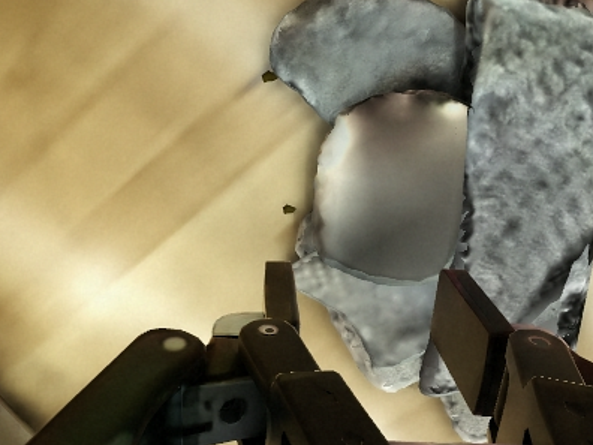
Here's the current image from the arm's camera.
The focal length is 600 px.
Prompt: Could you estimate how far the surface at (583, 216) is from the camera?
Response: 22.4 centimeters

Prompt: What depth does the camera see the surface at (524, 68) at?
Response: 19.8 centimeters

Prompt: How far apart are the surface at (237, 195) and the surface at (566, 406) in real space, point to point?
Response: 14.6 centimeters

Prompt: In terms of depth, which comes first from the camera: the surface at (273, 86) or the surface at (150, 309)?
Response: The surface at (273, 86)

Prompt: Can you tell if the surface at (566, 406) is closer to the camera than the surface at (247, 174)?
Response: Yep

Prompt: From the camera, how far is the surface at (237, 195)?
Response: 22.2 centimeters

